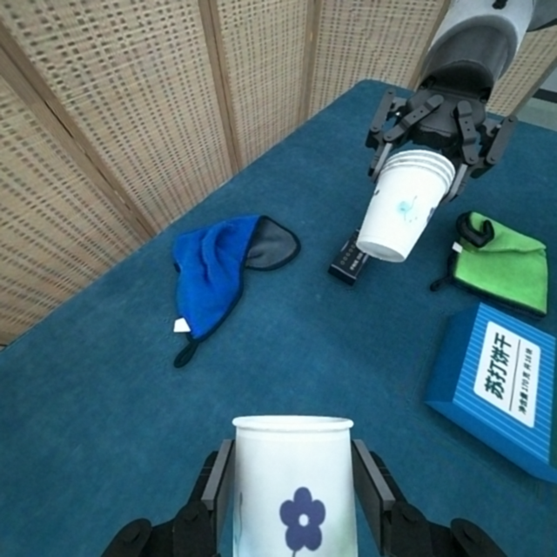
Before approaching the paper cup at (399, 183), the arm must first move 11 cm to the right and 20 cm up.
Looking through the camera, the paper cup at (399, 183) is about 21 cm away.
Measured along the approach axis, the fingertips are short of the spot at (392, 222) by 8 cm.
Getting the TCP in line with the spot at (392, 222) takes 10 cm to the right and 16 cm up.
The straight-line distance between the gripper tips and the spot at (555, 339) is 39 cm.
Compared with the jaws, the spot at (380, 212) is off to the right.
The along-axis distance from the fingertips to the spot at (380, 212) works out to 8 cm.
